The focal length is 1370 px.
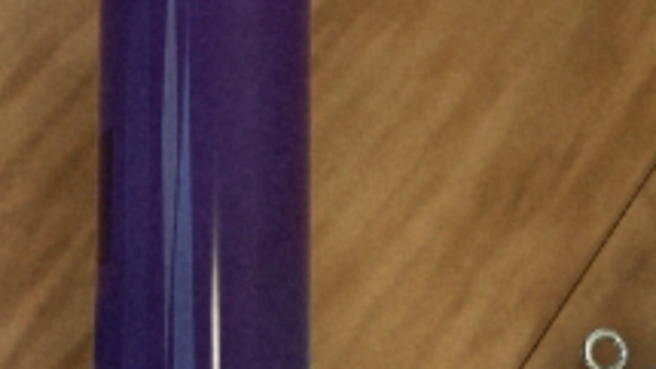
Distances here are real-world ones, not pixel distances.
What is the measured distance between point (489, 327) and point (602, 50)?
0.039 metres

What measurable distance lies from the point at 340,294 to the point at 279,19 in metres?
0.060

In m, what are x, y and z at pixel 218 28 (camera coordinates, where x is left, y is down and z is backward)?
(0.009, -0.012, -0.109)

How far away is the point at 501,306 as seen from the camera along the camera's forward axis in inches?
6.60

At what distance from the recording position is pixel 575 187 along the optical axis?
0.172m

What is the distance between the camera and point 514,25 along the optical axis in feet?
0.576

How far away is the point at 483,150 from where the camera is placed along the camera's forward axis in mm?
172

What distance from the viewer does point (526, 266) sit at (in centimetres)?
16.9

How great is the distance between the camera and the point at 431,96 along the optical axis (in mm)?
172

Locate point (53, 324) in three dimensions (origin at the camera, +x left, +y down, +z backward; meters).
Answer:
(0.032, 0.017, -0.160)

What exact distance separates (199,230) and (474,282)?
6.9 centimetres

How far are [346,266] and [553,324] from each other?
0.027 m

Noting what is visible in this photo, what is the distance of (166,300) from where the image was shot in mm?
104

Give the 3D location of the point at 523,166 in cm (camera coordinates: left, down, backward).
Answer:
(-2.4, -0.2, -17.2)

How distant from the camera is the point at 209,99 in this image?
10.7 cm

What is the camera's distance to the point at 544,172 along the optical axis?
0.172m
